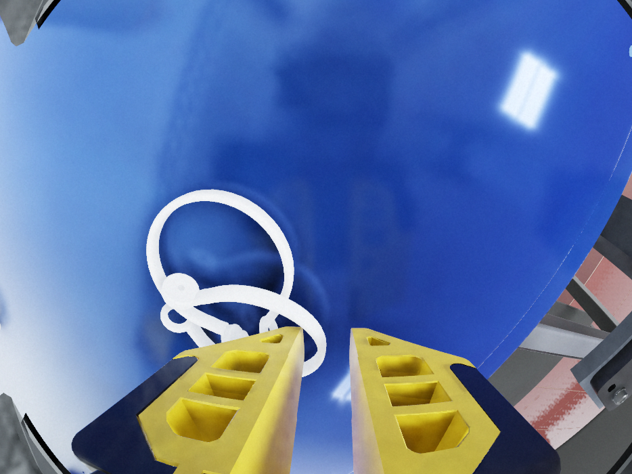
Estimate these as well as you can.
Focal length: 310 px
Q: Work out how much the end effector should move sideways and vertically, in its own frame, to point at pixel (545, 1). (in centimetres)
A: right: 6.1 cm / up: 10.4 cm
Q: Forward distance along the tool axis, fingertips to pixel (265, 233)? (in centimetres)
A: about 0.8 cm
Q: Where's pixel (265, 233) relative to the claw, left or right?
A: left
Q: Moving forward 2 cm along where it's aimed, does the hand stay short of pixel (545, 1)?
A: no
